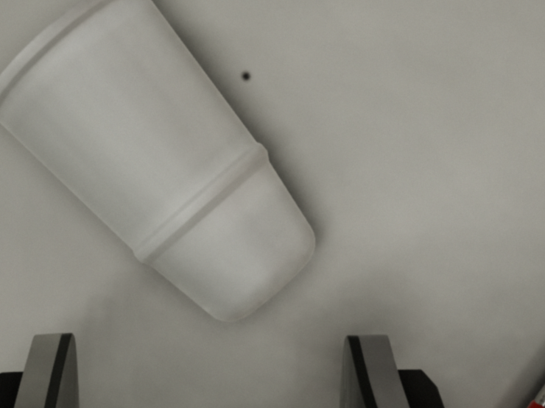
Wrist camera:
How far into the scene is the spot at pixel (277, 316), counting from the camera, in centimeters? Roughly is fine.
25 centimeters

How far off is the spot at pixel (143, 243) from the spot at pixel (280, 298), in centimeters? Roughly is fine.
4 centimeters

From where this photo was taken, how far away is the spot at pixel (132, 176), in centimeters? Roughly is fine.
21 centimeters

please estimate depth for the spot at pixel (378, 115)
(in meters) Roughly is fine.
0.24 meters

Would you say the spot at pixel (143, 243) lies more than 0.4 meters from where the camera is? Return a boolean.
false

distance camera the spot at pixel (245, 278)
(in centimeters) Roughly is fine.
22 centimeters

